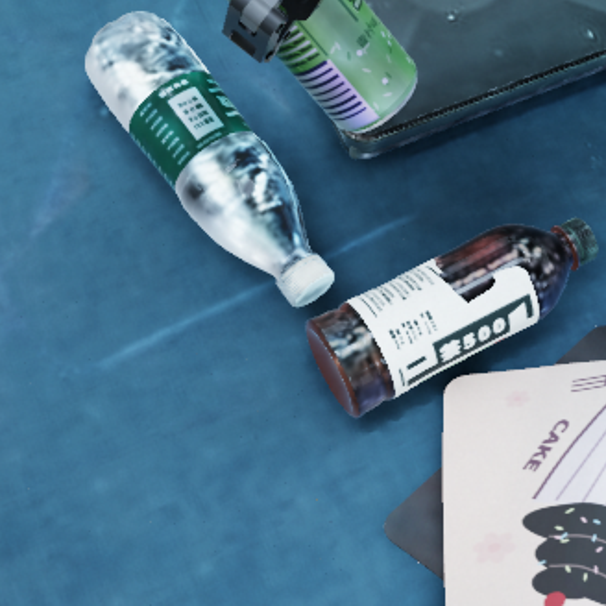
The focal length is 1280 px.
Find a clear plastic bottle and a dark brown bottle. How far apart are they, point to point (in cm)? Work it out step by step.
Clear plastic bottle: at (211, 156), depth: about 79.8 cm
Dark brown bottle: at (346, 340), depth: about 75.7 cm
Difference in the image plane: about 14.2 cm
Depth difference = 79.8 - 75.7 = 4.1 cm
Straight-line distance = sqrt(difference in the image plane^2 + depth difference^2) = sqrt(14.2^2 + 4.1^2) = 14.8 cm
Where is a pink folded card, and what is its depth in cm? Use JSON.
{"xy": [590, 424], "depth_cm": 77.6}
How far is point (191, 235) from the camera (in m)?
0.846
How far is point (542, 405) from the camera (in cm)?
79.2
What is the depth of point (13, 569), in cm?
74.7
